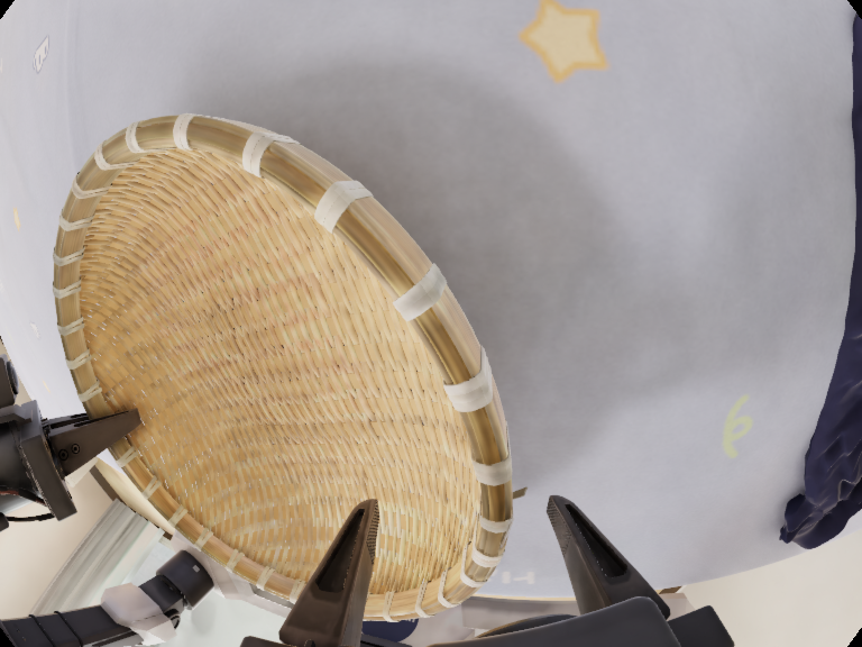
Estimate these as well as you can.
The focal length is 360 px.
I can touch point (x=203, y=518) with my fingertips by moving 18.8 cm to the left, 9.1 cm down and 6.1 cm forward.
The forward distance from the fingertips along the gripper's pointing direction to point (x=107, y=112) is 7.1 cm.
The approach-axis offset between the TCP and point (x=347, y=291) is 4.9 cm.
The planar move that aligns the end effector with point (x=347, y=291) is 5.1 cm to the left and 8.0 cm up.
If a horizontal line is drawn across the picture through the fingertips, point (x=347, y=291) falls above it.
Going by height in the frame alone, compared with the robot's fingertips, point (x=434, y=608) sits lower.
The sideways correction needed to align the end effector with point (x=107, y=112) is 24.2 cm to the left.
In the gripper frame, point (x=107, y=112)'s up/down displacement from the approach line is 21.3 cm up.
